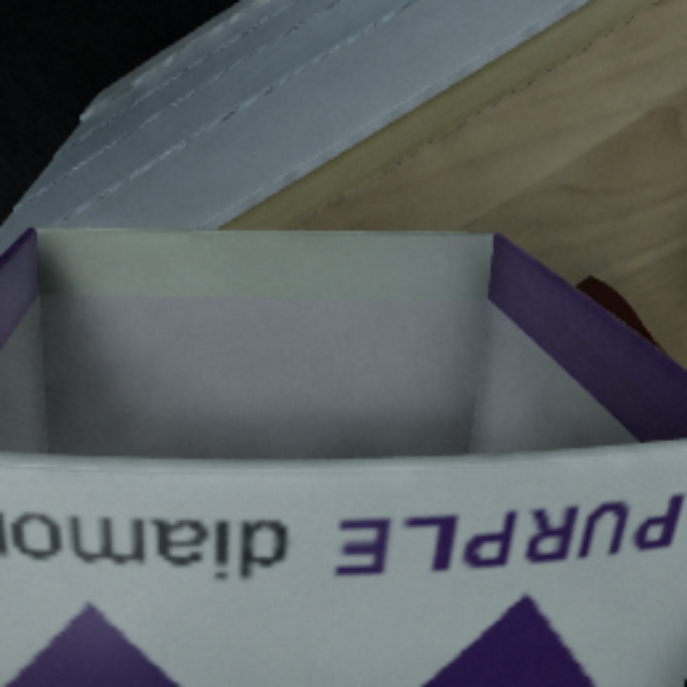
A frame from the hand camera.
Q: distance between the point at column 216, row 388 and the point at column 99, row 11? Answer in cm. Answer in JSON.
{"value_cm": 95.1}
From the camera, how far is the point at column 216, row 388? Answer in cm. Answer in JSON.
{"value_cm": 14.2}
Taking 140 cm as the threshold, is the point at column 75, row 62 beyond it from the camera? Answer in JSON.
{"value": false}
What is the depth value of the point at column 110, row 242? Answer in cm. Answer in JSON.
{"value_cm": 13.0}
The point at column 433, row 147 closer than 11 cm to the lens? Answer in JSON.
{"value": false}
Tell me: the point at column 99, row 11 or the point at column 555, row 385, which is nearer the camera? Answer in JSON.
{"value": "point at column 555, row 385"}
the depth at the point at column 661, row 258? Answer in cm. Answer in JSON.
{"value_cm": 21.5}
